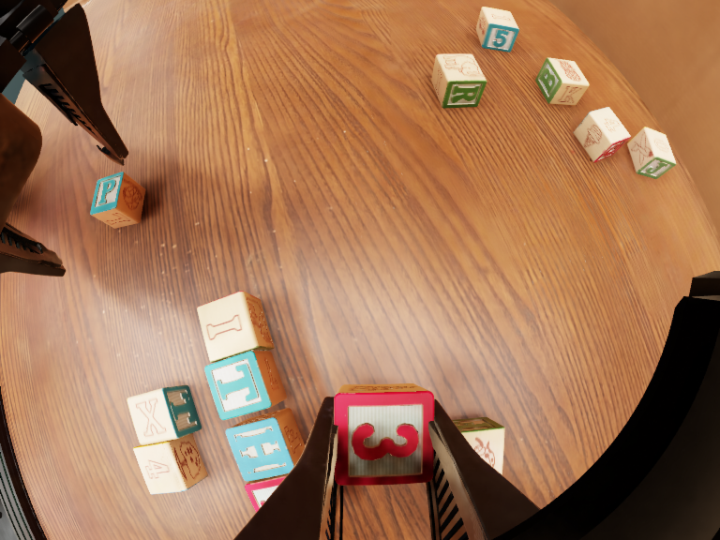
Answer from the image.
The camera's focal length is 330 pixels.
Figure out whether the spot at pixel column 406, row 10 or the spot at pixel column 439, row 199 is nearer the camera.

The spot at pixel column 439, row 199.

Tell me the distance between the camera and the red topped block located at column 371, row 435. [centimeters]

Approximately 8.8 centimeters.

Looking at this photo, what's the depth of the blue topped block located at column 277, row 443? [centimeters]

Approximately 14.1 centimeters.

